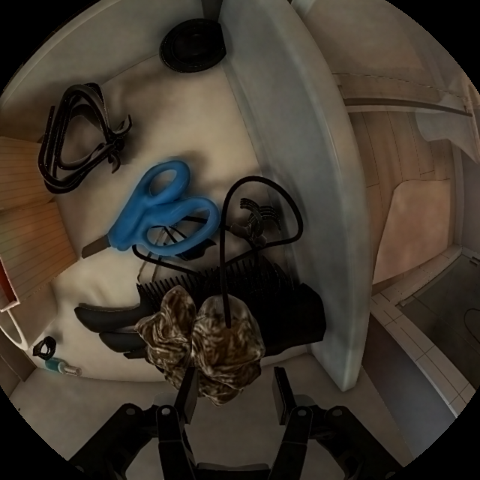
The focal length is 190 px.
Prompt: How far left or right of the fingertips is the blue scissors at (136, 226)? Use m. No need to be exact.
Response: 0.07 metres to the left.

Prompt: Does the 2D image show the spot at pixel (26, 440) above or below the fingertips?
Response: Below.

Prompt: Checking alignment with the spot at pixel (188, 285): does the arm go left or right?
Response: Left.

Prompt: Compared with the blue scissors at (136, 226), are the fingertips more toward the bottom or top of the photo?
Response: Bottom.

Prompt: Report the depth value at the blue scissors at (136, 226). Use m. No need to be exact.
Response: 0.12 metres.

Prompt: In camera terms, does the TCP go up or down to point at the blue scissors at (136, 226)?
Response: Up.

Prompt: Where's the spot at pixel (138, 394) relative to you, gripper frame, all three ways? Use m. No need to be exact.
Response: 0.13 metres to the left, 0.12 metres down, 0.05 metres forward.

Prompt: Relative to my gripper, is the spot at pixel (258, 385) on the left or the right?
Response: Right.

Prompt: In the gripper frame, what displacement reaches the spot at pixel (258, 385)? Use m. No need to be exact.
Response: 0.02 metres to the right, 0.07 metres down, 0.05 metres forward.

